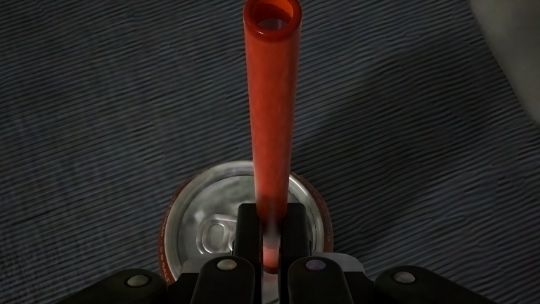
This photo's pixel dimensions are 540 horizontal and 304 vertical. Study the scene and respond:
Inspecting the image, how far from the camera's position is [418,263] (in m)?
0.334

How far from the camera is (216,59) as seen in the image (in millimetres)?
369

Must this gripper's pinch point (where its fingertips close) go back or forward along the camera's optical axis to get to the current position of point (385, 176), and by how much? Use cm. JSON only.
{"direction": "forward", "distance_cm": 16.4}

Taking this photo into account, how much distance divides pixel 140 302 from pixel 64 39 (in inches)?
11.11

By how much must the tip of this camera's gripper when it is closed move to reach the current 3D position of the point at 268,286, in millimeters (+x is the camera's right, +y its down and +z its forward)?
(-1, 21, 30)

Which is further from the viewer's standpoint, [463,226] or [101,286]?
[463,226]

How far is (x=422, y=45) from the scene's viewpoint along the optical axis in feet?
1.219

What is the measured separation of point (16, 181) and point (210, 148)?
107 mm

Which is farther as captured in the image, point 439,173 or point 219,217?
point 439,173

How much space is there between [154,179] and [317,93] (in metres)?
0.104

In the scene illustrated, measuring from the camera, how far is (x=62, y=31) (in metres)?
0.374

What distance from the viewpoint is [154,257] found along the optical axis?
33.5 cm

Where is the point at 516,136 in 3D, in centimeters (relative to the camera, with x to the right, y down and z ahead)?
(13.8, -0.9, 35.4)

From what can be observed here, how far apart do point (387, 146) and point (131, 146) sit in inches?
5.63

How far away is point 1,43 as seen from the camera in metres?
0.372

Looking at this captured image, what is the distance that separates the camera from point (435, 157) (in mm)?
351

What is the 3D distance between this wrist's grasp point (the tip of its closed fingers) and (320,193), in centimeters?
16.4

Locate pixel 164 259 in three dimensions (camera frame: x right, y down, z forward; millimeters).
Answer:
(-37, 38, 222)

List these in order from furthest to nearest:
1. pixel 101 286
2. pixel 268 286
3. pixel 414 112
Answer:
pixel 414 112
pixel 268 286
pixel 101 286

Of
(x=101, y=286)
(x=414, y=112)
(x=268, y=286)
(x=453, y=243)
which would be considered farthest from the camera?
(x=414, y=112)

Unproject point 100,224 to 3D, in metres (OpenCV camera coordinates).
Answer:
(-0.091, 0.039, 0.340)

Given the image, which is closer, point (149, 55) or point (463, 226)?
point (463, 226)

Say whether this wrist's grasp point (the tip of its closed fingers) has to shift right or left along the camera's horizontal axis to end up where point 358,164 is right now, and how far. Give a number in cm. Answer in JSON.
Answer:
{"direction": "right", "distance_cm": 4.8}

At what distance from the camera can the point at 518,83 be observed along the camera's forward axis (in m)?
0.367

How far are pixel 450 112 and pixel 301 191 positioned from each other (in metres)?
0.170

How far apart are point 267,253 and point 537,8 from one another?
0.270 metres

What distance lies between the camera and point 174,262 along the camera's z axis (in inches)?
8.44
